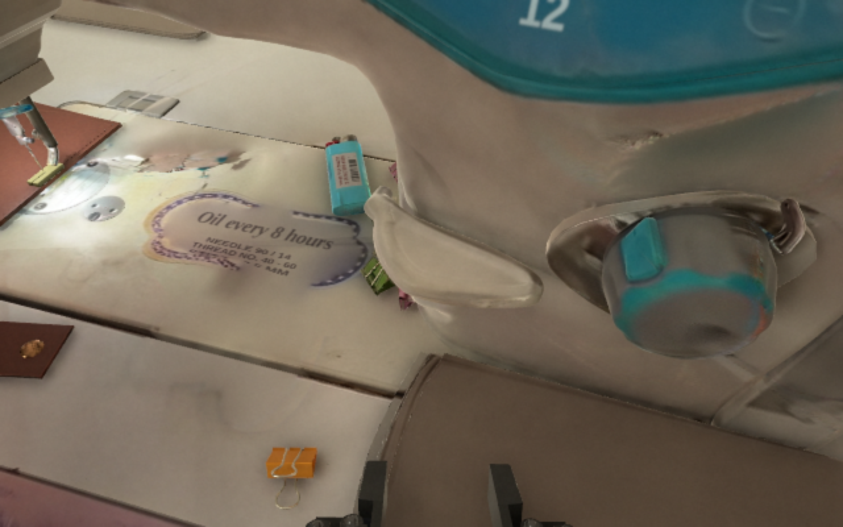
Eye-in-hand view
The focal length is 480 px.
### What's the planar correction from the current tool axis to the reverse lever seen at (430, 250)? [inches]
left: 0.1, then up: 3.2

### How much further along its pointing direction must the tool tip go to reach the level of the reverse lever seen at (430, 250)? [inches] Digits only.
0.6

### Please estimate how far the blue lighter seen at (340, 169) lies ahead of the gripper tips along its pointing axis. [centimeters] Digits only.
18.8

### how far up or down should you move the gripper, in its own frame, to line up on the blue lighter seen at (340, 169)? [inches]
up: 3.9

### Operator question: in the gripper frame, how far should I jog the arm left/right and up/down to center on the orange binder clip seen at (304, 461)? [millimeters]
left: 54, then down: 11

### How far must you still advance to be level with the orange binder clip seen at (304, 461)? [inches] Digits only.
1.1

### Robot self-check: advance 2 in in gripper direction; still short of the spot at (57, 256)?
Yes.

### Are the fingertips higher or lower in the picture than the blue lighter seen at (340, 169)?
Lower.

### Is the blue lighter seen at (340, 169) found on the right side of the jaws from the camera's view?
No.

